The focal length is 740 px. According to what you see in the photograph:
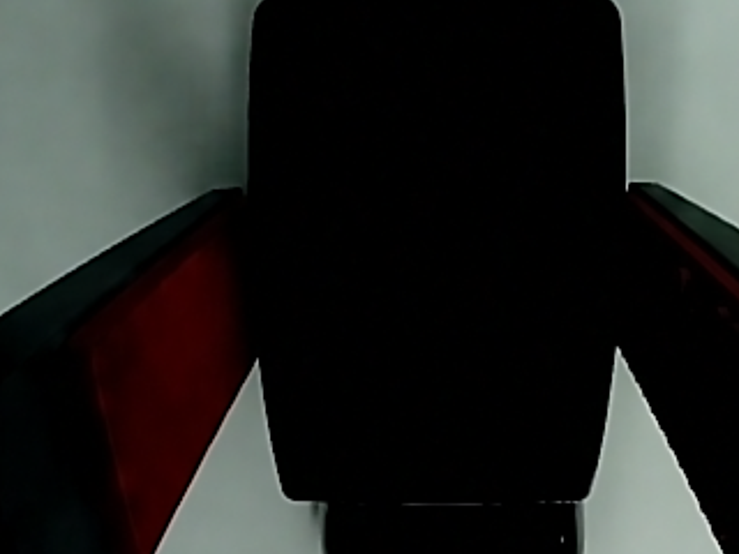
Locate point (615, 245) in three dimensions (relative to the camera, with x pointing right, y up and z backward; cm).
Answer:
(3.0, 0.4, -8.8)

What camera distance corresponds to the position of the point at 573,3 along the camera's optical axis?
0.264ft

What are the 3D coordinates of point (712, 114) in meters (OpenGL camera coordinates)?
(0.054, 0.027, -0.107)

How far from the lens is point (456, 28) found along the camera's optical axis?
82mm

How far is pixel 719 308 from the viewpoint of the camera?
0.058 m

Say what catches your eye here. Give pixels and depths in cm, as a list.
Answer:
- black seat belt buckle [430,285]: 9.0 cm

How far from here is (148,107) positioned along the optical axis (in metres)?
0.115

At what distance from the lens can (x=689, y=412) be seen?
0.065 meters

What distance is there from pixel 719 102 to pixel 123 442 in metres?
0.099

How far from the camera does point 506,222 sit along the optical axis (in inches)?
3.43

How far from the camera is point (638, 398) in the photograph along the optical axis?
5.38 inches

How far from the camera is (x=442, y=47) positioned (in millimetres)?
82

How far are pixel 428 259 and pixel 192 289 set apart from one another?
1.14 inches
